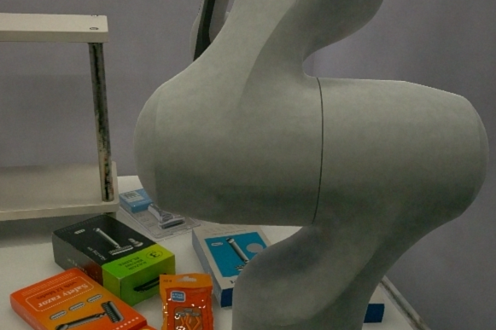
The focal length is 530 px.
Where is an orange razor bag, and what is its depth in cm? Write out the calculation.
Pixel: (195, 307)
Endpoints: (161, 327), (214, 324)
Apparent size = √((214 − 161)² + (327 − 324)²) = 53 px
Real size ≈ 6.9 cm
Depth = focal length × real size ÷ apparent size = 530 × 6.9 ÷ 53 = 69.0 cm
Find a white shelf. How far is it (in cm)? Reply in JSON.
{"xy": [88, 197], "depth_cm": 92.9}
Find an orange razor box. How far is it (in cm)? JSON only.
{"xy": [107, 327], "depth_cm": 68.0}
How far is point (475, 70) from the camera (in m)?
0.684
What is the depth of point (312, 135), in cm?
34.1
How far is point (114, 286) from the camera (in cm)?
73.9
